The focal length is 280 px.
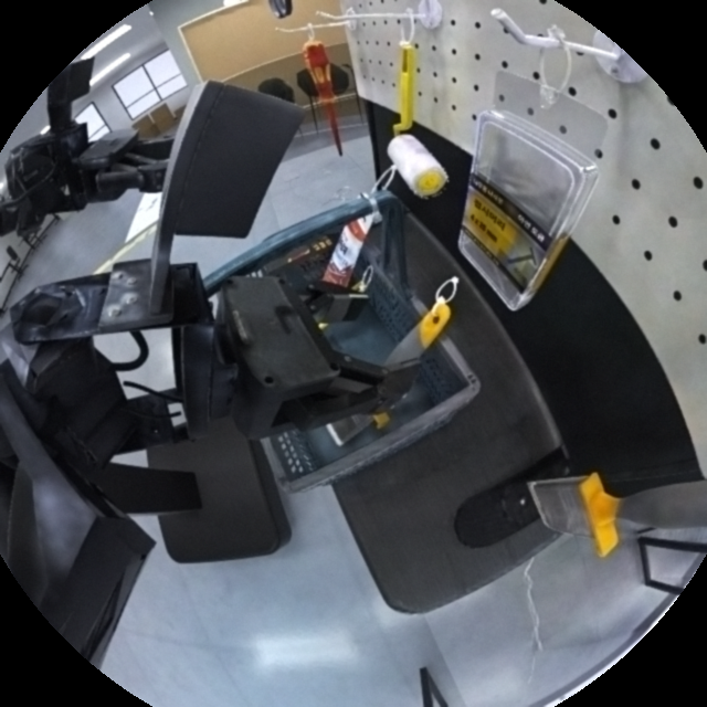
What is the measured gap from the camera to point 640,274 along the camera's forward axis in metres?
0.099

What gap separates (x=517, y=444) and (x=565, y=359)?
137mm

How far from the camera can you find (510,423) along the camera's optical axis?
1.137ft

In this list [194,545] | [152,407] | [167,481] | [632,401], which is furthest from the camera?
[194,545]

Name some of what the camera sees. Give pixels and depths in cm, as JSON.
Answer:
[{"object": "paint roller", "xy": [420, 177], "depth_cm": 23.1}, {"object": "clear pack", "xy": [516, 203], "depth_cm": 10.2}]

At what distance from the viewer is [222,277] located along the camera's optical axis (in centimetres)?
18.3

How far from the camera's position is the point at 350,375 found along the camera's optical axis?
0.560 ft

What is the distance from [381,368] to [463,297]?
324 millimetres

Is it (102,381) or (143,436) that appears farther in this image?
(143,436)

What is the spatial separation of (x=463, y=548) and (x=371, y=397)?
30.0cm

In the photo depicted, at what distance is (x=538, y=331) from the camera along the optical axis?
31.3cm

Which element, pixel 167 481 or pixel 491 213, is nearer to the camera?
pixel 491 213

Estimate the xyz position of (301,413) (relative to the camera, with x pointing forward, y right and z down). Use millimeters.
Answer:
(139, -27, 31)

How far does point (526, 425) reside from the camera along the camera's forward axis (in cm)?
34.1

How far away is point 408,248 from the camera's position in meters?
0.496

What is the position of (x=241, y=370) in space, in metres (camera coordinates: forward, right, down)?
(0.123, -0.052, 0.008)

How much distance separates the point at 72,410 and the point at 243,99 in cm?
12.4

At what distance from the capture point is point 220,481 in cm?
86.5
